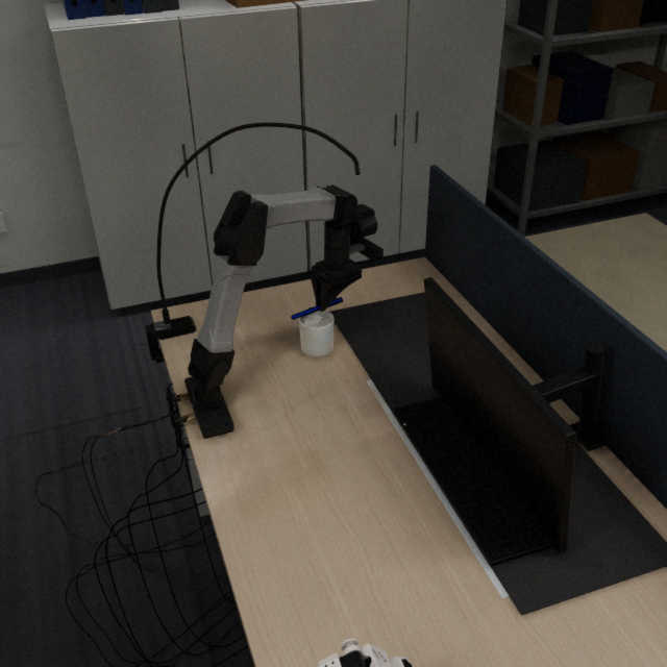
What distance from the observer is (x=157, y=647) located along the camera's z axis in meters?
2.02

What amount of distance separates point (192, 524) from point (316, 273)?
1.06 meters

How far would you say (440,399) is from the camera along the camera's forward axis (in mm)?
1664

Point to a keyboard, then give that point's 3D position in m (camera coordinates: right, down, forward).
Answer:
(448,456), at (0.229, 0.245, 1.519)

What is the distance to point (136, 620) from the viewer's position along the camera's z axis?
209.2cm

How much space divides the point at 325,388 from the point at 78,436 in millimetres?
1340

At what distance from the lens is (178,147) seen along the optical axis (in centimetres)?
302.1

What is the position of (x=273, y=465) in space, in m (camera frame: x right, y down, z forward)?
(-0.120, 0.264, 1.534)

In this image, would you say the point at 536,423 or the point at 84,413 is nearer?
the point at 536,423

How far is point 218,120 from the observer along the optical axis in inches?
118.79

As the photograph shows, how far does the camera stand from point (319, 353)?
181.9 centimetres

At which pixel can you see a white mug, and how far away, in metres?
(312, 338), 1.792 metres

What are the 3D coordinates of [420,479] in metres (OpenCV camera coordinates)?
(0.170, 0.286, 1.494)

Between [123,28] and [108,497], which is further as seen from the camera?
[123,28]

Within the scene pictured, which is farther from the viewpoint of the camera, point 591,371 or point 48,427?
point 48,427

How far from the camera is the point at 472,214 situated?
1.90 metres

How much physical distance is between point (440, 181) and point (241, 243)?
2.497ft

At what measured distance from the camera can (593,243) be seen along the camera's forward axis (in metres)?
2.28

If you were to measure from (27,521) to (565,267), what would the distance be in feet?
5.91

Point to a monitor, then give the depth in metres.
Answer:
(468, 364), 1.437 metres
